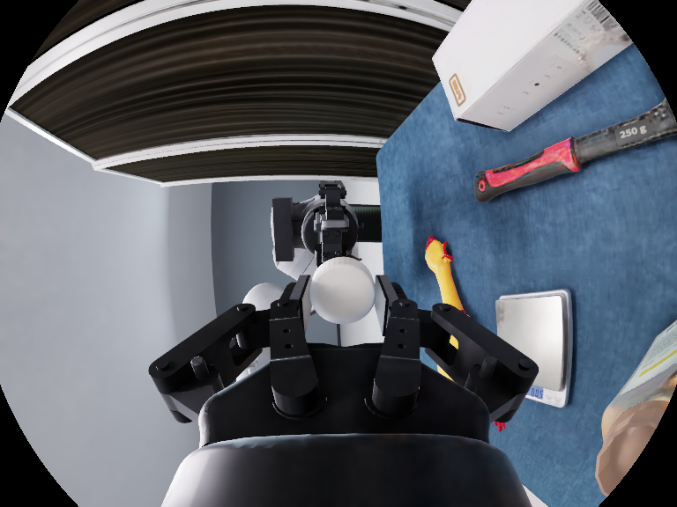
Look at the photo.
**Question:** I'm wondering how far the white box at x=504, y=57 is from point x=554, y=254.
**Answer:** 0.191 metres

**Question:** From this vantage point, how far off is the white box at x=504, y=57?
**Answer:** 0.128 metres

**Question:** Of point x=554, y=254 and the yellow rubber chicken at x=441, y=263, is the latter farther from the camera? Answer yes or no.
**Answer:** yes

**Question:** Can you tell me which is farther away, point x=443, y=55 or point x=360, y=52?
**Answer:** point x=360, y=52

